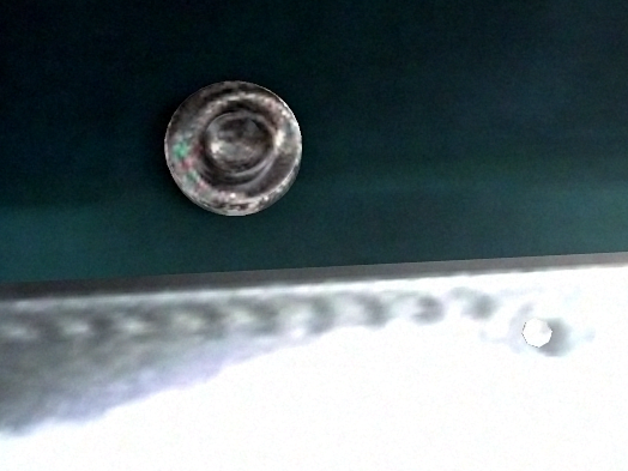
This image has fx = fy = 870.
Estimate, in the real 3D scene, the distance from the round metal disc @ x=237, y=142 to pixel x=225, y=207.
(A) 29 mm
(B) 18 mm
(C) 45 mm
B
please estimate depth for pixel x=225, y=207
(A) 413 mm
(B) 763 mm
(C) 224 mm
C
What's the camera depth reading for the round metal disc @ x=237, y=142?
(A) 228 mm
(B) 119 mm
A
Tell me if pixel x=253, y=210 is nearer to the camera than 100 mm.
(A) Yes
(B) No
B
Let me know the depth of pixel x=188, y=133.
(A) 744 mm
(B) 228 mm
(C) 1345 mm
(D) 412 mm
B
Judging from the image, how far is pixel x=255, y=151 from pixel x=253, y=210?
(A) 33 mm
(B) 15 mm
B
What's the depth of pixel x=222, y=109 in this frame?
(A) 494 mm
(B) 2324 mm
(C) 1072 mm
(D) 228 mm
D
